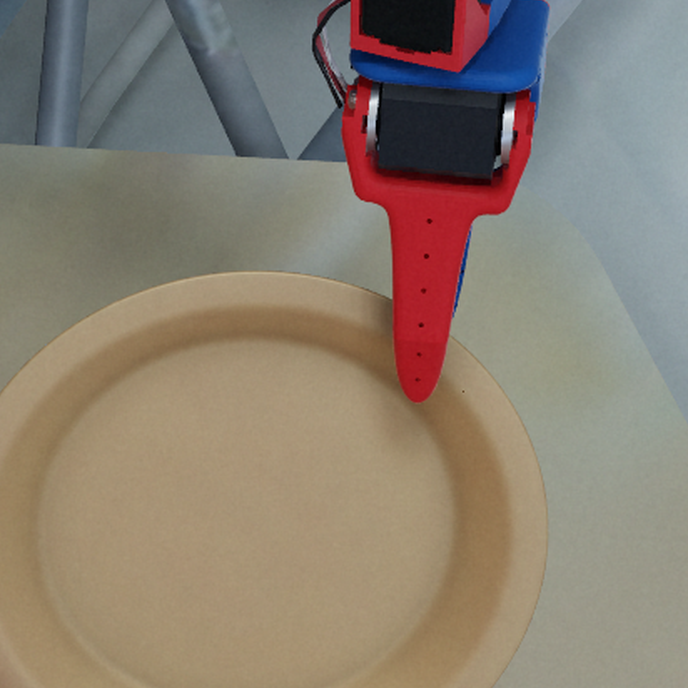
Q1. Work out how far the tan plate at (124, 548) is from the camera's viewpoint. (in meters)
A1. About 0.93 meters

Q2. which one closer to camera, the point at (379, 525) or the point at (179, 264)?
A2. The point at (379, 525)

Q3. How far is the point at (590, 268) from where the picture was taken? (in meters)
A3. About 1.30 meters

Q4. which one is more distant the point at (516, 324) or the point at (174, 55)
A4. The point at (174, 55)

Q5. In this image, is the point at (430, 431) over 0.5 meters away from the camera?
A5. Yes

